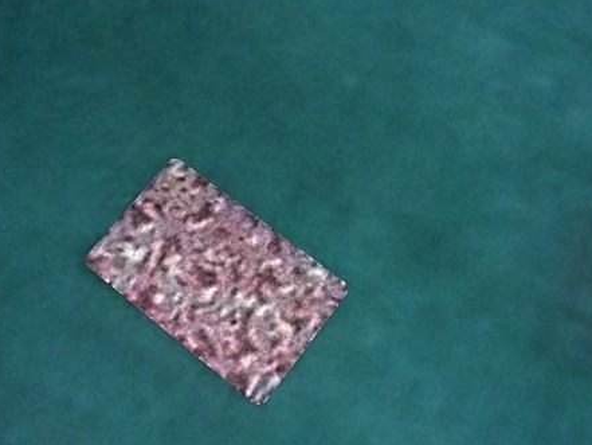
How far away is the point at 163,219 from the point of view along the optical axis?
311mm

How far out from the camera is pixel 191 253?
30.8 cm

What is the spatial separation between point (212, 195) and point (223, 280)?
34 millimetres

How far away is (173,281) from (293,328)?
0.05m

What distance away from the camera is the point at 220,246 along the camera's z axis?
1.016 ft

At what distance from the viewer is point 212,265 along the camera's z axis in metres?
0.31

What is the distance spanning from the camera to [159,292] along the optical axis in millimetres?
301

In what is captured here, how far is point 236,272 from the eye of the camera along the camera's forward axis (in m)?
0.31

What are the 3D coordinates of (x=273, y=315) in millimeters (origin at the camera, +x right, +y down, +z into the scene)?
(-8, 34, 303)

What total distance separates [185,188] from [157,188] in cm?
1.1

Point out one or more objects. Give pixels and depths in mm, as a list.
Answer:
- pink patterned card (198, 282): 304 mm

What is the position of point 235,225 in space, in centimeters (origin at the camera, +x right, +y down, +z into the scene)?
(-2.3, 0.1, 31.3)

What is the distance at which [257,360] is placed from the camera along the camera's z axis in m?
0.30

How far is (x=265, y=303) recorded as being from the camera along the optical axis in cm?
30.4
